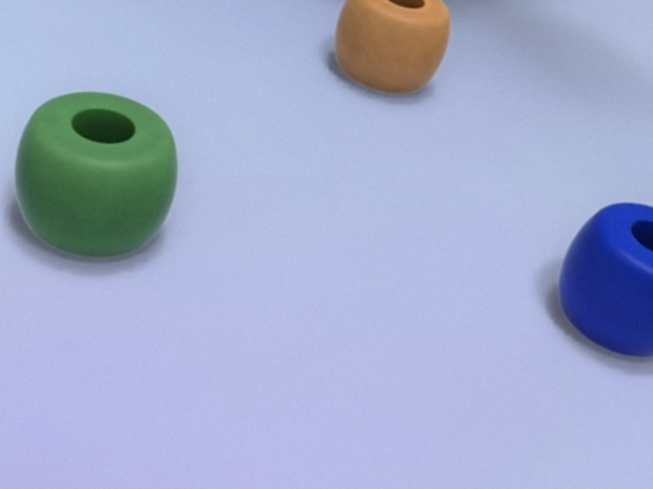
From the lens, the orange bead located at (x=396, y=28) is about 247 millimetres away.
The actual distance between the blue bead located at (x=622, y=258) and the orange bead located at (x=396, y=28) is close to 88 millimetres.
Measured from the camera, the blue bead located at (x=622, y=258) is 189 millimetres away.
Relative to the camera, pixel (x=137, y=217) sits at a depth of 179 millimetres.
The range from the camera to pixel (x=341, y=66) is 260 millimetres.
